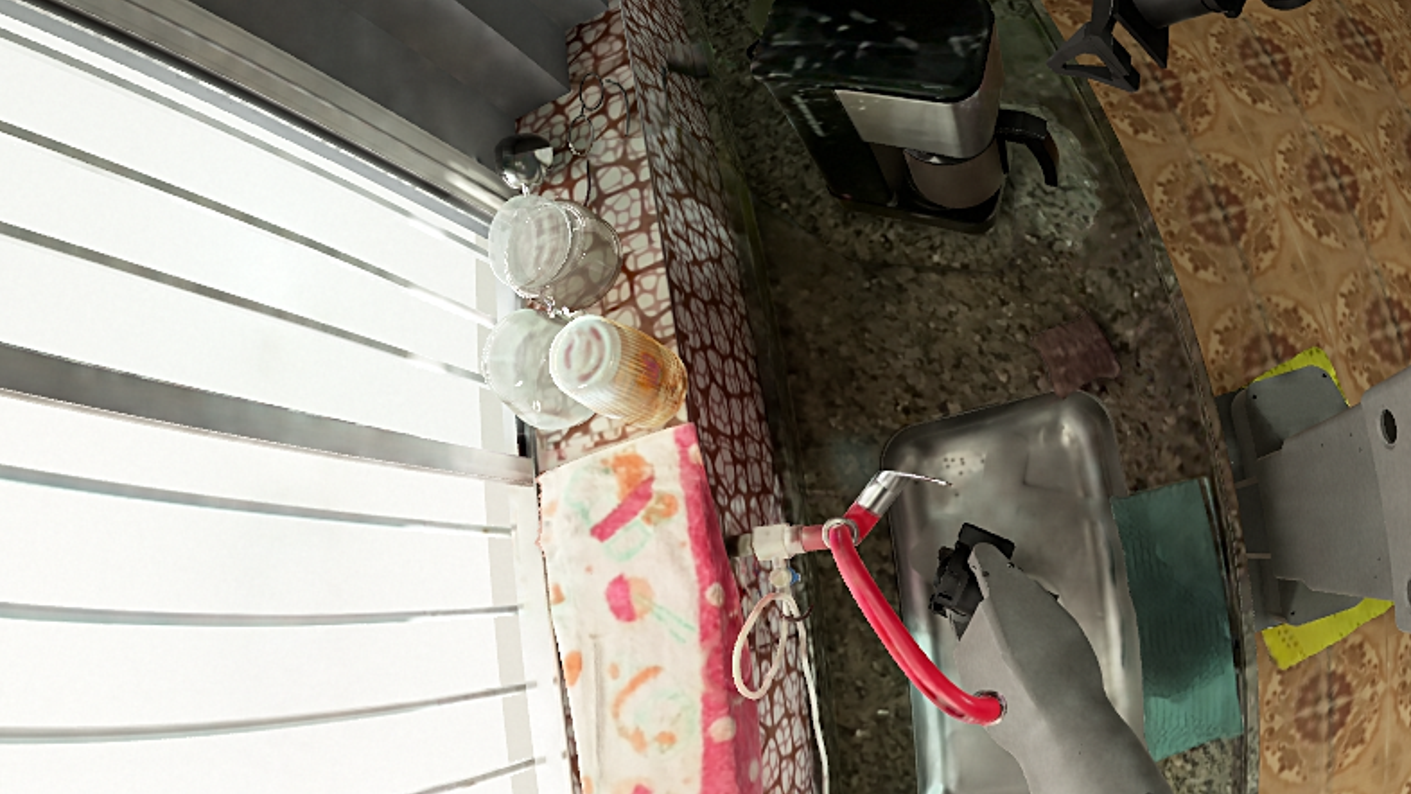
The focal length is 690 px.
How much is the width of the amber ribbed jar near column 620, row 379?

That'd be about 8 cm.

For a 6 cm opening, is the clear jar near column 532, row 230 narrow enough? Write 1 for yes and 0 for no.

0

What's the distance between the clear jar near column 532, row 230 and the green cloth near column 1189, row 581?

approx 82 cm

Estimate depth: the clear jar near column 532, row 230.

The clear jar near column 532, row 230 sits about 64 cm away.

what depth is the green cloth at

The camera is 58 cm from the green cloth.

